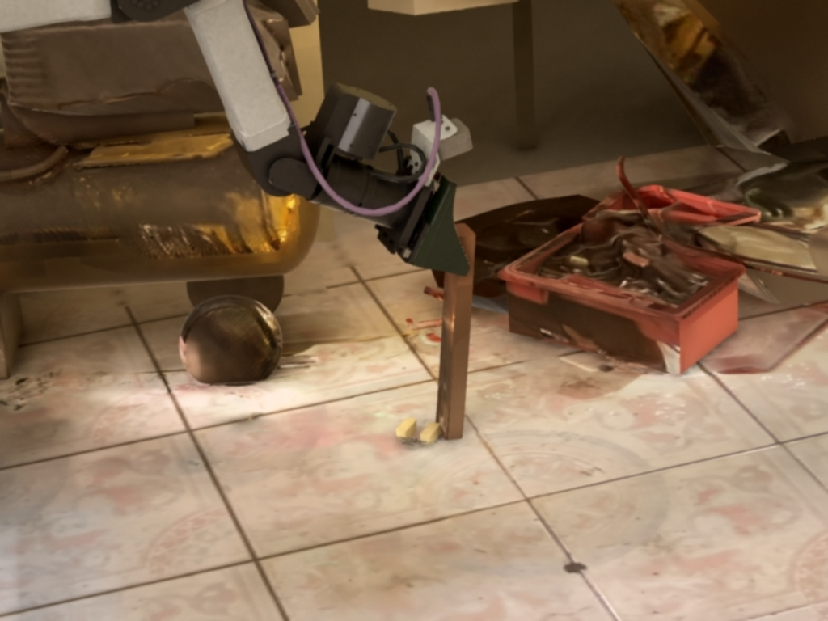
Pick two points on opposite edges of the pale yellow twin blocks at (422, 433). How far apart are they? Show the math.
Actual size ≈ 4.7 cm
Edge pixels: (396, 429), (437, 436)
Size in the image = √((437 − 396)² + (436 − 429)²) = 42 px
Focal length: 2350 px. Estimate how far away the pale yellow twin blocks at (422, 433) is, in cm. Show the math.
Distance = focal length × actual size / size in the image = 2350 × 4.7 / 42 = 263.0 cm
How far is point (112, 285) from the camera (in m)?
2.842
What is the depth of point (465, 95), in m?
3.638
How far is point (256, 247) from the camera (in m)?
2.785
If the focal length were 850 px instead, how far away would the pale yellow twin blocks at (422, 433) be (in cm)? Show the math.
Distance = focal length × actual size / size in the image = 850 × 4.7 / 42 = 95.1 cm
